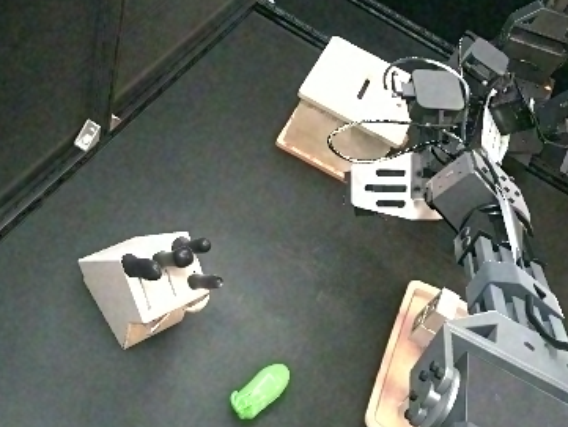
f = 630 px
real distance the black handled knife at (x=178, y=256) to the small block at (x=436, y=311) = 32.3 cm
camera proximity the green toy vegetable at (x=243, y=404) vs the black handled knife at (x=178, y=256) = the black handled knife
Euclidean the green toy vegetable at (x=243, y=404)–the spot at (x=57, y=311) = 21.5 cm
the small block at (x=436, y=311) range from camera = 71.0 cm
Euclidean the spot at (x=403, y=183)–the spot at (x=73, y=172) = 39.7 cm
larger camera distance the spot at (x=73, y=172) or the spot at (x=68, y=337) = the spot at (x=73, y=172)
